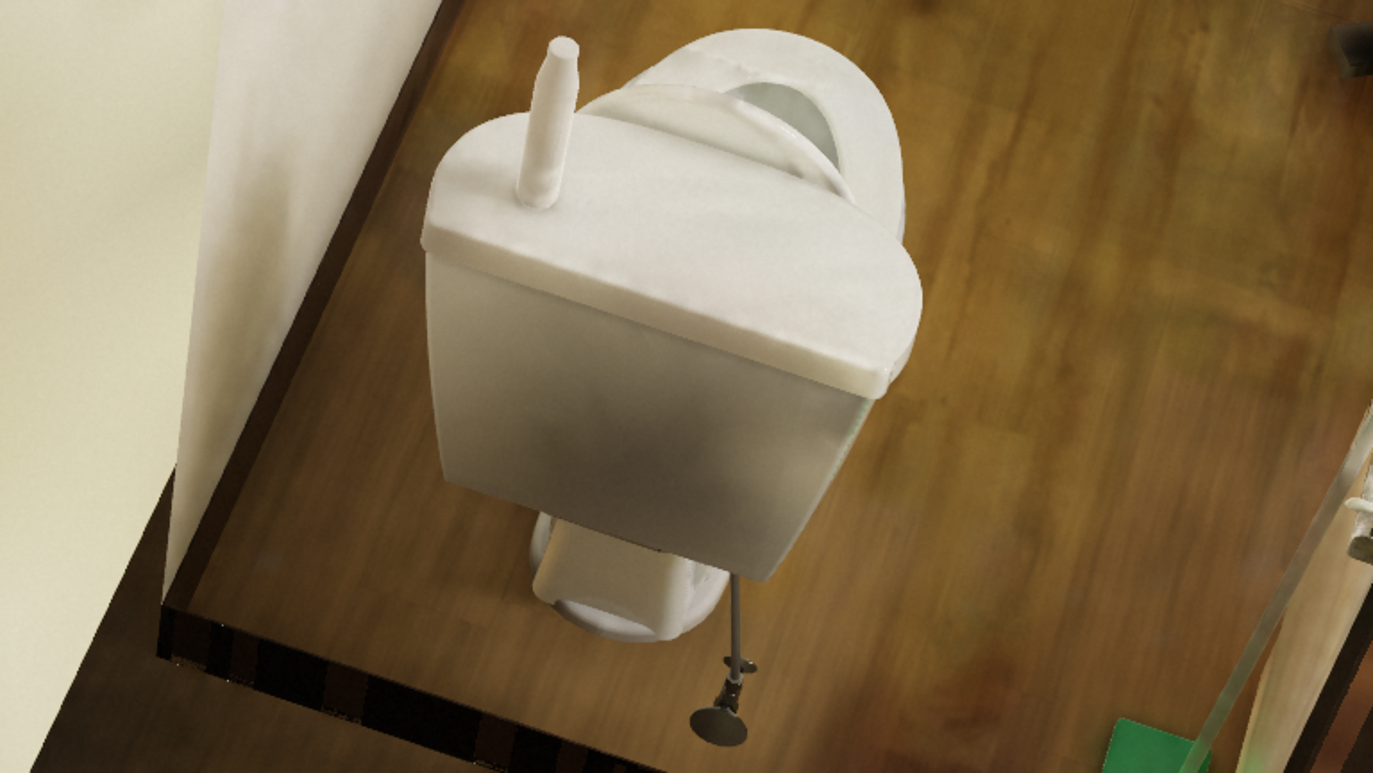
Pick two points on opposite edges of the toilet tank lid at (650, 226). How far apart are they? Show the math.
True span ≈ 47.6 cm
Endpoints: (443, 158), (920, 315)
Span in pixels = √((920 − 443)² + (315 − 158)²) = 502 px
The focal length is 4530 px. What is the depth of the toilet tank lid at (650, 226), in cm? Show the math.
Depth = focal length × true span ÷ span in pixels = 4530 × 47.6 ÷ 502 = 429.5 cm
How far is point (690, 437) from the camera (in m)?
4.378
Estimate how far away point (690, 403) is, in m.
4.340
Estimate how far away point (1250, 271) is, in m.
5.414
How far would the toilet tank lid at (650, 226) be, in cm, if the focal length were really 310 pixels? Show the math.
Depth = focal length × true span ÷ span in pixels = 310 × 47.6 ÷ 502 = 29.4 cm
